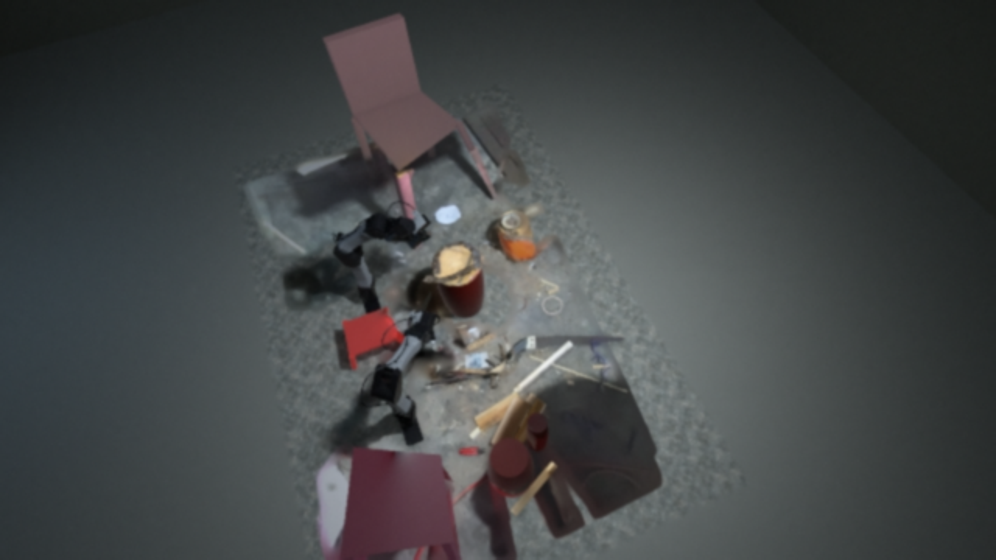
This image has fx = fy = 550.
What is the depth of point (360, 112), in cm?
251.9
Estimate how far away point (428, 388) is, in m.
2.293
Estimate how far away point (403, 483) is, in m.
1.822
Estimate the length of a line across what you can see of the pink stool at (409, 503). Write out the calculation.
Physical size: about 37.9 cm
Edge pixels: (347, 503), (452, 503)
Apparent size = 452 - 347 = 105 px
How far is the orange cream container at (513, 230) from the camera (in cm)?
253.2
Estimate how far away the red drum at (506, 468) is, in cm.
190.1
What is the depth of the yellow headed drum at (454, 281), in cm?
228.4
